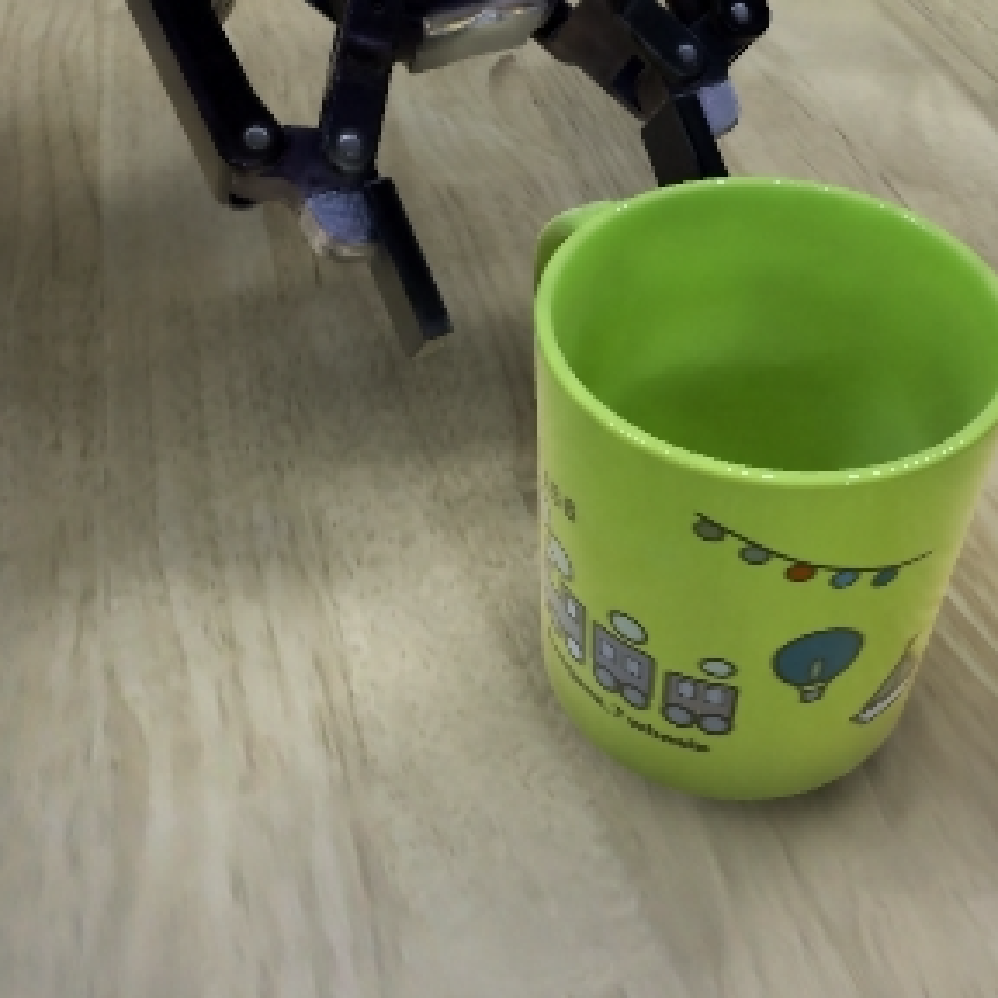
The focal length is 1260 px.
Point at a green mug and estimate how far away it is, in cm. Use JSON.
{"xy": [680, 421], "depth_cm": 29.1}
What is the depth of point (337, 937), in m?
0.240
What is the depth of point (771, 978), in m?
0.236
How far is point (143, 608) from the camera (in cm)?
29.4
